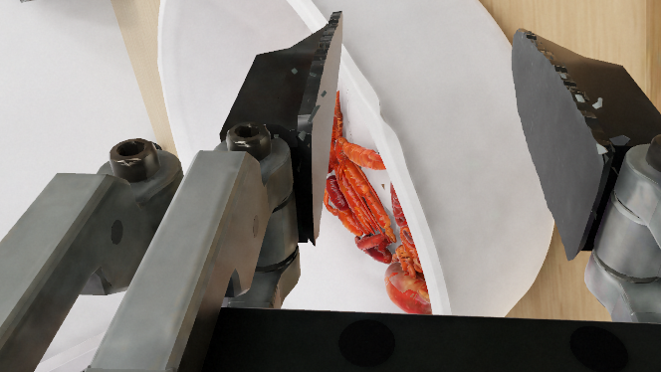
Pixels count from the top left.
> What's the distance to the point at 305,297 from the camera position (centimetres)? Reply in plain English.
In camera coordinates, the point at 305,297 has a depth of 34.9 cm.
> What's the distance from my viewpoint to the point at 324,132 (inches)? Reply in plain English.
The estimated depth of the point at 324,132 from the camera is 3.4 in.
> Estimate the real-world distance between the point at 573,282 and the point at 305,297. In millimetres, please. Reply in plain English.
The point at 573,282 and the point at 305,297 sit about 168 mm from each other.
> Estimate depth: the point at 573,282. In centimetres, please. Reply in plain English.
The point at 573,282 has a depth from the camera of 23.9 cm.
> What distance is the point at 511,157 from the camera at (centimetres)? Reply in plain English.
The point at 511,157 sits 19.4 cm from the camera.
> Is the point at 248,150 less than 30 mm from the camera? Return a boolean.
False
